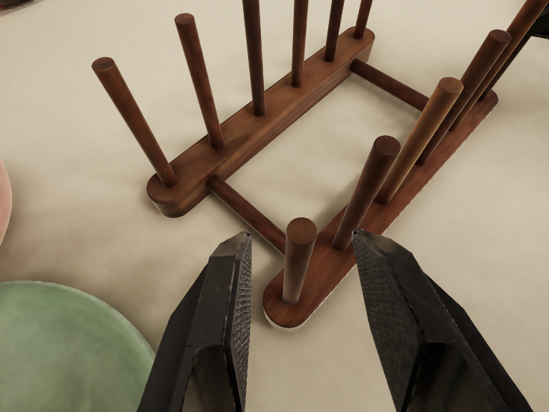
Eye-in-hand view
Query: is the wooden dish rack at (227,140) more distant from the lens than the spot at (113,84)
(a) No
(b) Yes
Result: b
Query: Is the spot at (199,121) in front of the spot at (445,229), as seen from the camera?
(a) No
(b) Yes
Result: a
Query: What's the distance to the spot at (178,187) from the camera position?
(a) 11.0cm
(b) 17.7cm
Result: b
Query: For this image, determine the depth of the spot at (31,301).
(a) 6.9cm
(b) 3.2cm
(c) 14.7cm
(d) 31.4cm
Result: c
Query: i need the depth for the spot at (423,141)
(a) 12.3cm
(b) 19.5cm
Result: a
